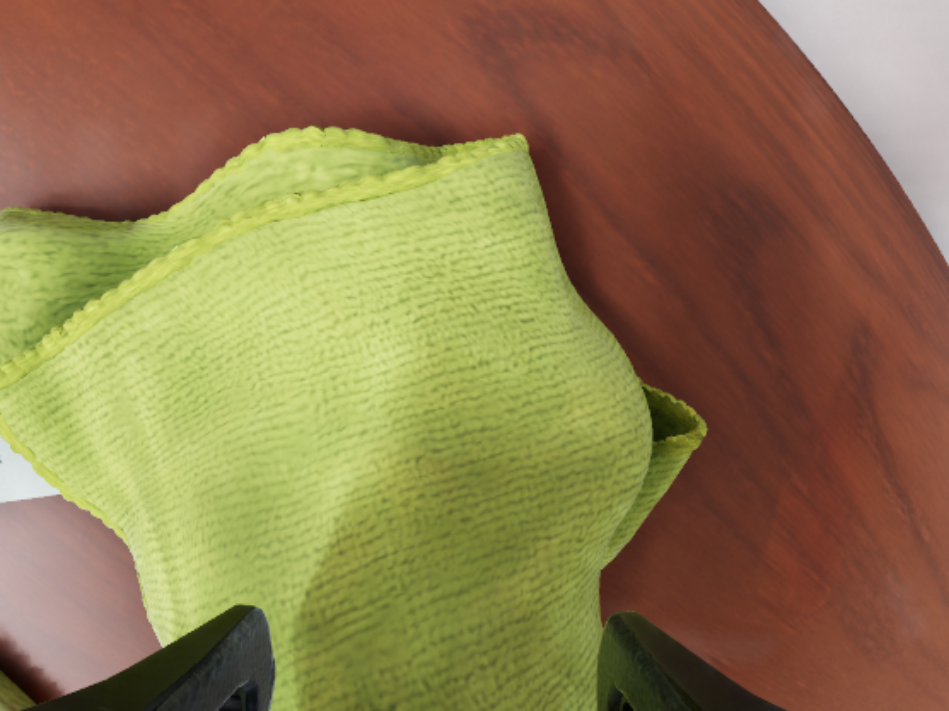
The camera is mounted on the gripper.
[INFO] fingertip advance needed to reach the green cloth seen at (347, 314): 4.6 cm
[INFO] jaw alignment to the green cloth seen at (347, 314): left 1.8 cm, then up 4.2 cm
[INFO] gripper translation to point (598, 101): right 4.4 cm, then up 9.1 cm, then forward 10.7 cm
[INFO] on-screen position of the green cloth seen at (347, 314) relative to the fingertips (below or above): above
